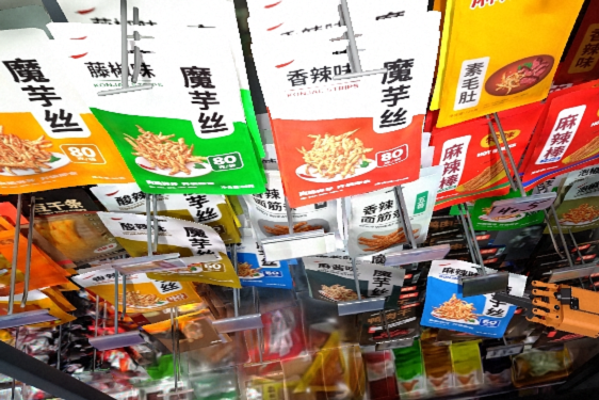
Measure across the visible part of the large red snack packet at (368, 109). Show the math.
Physical size ~ 16.9 cm
Edge pixels: (275, 130), (428, 97)
Size in pixels = sqrt((428 - 275)**2 + (130 - 97)**2) = 157 px
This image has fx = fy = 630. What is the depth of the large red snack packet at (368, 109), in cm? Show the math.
Distance = focal length * physical size / size in pixels = 630 * 16.9 / 157 = 67.8 cm
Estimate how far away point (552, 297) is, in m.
1.18
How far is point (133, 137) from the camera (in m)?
0.73
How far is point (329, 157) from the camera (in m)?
0.74
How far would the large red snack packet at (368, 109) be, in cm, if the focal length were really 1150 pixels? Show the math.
Distance = focal length * physical size / size in pixels = 1150 * 16.9 / 157 = 123.8 cm
